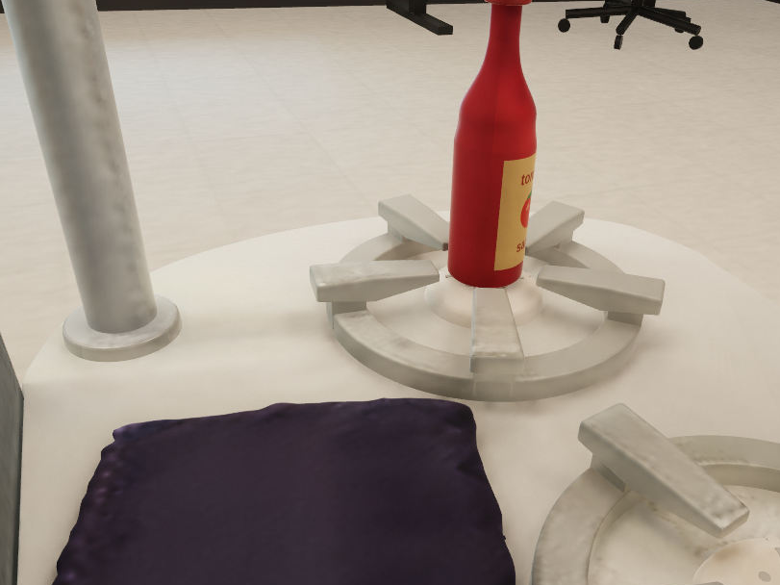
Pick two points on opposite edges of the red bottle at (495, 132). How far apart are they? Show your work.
Real span ≈ 3.0 cm
Edge pixels: (455, 130), (536, 135)
Span in pixels = √((536 - 455)² + (135 - 130)²) = 81 px
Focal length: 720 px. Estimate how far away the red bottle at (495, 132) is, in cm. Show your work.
Distance from the camera = focal length × real span / span in pixels = 720 × 3.0 / 81 = 26.7 cm
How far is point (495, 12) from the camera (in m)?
0.243
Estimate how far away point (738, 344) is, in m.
0.292
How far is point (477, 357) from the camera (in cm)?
23.6
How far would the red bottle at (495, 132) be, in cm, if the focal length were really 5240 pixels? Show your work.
Distance from the camera = focal length × real span / span in pixels = 5240 × 3.0 / 81 = 194.1 cm
